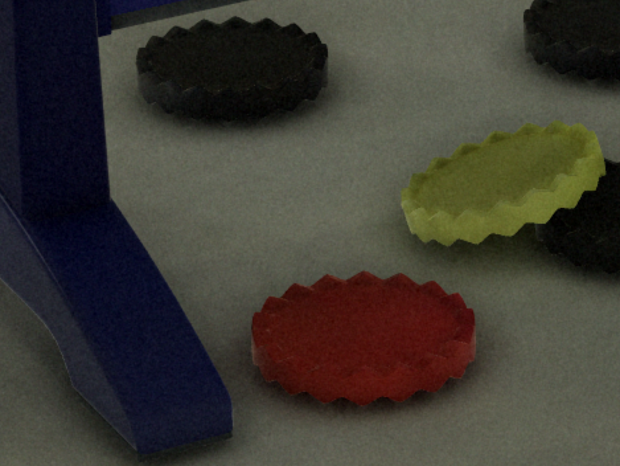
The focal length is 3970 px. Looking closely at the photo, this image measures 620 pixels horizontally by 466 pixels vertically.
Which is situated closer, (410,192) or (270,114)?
(410,192)

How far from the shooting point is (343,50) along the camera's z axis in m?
0.685

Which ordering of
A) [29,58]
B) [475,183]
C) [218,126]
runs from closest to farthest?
[29,58]
[475,183]
[218,126]

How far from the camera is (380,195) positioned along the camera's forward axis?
63.1 cm

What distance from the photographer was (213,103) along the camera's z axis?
0.656 metres

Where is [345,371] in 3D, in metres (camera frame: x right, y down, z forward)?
(0.005, 0.020, 0.566)

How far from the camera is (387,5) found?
2.307ft

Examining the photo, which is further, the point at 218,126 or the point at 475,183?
the point at 218,126

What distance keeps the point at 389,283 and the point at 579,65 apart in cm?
9.2

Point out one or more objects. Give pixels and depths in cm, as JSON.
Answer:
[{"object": "yellow disc", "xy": [537, 175], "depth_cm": 61.0}, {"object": "black disc", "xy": [189, 78], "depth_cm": 66.4}, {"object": "red disc", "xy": [436, 340], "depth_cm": 57.4}]

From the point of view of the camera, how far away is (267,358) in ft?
1.872

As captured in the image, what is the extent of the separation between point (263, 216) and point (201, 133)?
0.035 meters

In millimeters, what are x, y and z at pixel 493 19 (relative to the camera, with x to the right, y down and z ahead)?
(32, -37, 696)

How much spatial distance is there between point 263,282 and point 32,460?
0.063 metres

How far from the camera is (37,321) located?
1.952 ft

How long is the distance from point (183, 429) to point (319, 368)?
0.024 meters

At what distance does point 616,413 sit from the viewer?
563mm

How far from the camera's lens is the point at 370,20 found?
69.7 centimetres
